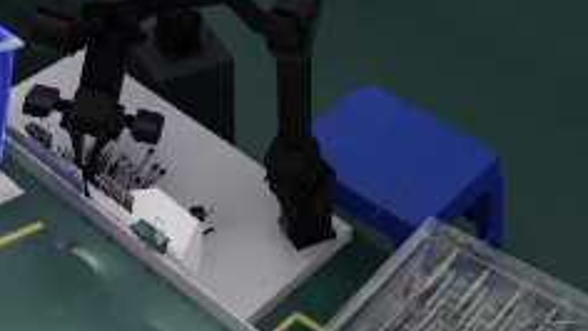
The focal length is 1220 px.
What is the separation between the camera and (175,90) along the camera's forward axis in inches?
78.92

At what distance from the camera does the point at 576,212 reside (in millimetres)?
2864

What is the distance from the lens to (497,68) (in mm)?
3247

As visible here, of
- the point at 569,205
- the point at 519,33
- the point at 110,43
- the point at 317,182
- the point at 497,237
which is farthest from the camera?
the point at 519,33

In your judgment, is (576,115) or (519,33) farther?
(519,33)

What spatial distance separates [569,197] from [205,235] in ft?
4.608

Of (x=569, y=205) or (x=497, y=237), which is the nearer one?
(x=497, y=237)

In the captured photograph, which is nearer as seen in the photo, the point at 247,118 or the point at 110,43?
the point at 110,43

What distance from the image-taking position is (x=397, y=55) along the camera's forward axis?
3.275 m

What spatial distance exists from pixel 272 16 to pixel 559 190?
63.97 inches

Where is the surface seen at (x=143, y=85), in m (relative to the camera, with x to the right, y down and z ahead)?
(-0.253, -0.134, 2.050)

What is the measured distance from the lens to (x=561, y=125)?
3086mm

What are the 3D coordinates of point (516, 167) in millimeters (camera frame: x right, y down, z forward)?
(539, 6, 2970)

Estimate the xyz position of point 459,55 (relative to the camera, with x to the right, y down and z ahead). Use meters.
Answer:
(0.444, -0.294, 3.282)

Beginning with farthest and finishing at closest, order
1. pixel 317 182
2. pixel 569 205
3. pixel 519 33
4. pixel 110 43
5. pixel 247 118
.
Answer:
pixel 519 33
pixel 247 118
pixel 569 205
pixel 317 182
pixel 110 43

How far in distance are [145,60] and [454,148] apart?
69.6 cm

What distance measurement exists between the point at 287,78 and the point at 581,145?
1.663 metres

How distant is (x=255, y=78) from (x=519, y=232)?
81.8cm

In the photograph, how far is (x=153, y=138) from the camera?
5.376 feet

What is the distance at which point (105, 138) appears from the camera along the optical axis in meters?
1.642

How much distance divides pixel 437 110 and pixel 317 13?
1.661 meters

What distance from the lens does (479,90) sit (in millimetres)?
3178

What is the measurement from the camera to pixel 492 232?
250.9 cm
